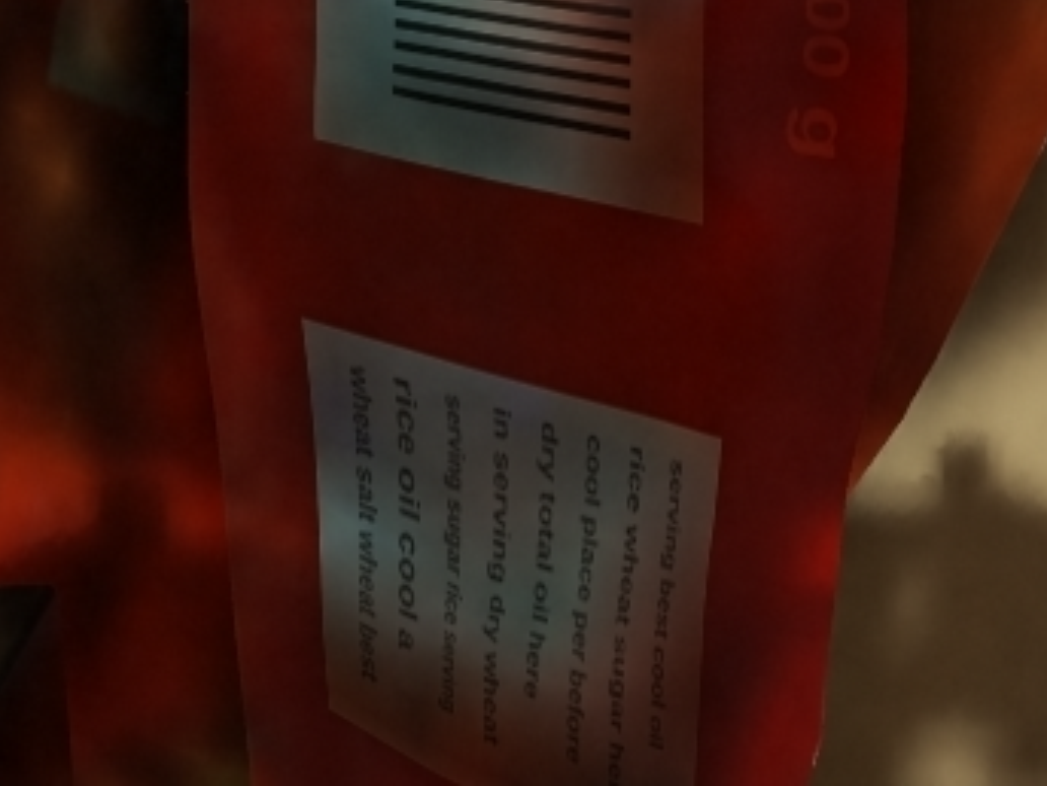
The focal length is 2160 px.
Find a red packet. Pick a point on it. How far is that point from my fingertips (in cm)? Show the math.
Where the fingertips would meet: pixel (590, 637), depth: about 19.1 cm
Red packet: pixel (549, 345), depth: about 20.6 cm
Ahead = object depth - fingertip depth = 20.6 - 19.1 = 1.5 cm
Right of the fingertips: about -0.4 cm
Down from the fingertips: about -2.5 cm
Total distance = sqrt(ahead^2 + right^2 + down^2) = sqrt(1.5^2 + (-0.4)^2 + (-2.5)^2) = 2.9 cm
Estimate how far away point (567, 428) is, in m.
0.208
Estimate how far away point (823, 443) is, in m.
0.210
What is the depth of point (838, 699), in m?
0.276
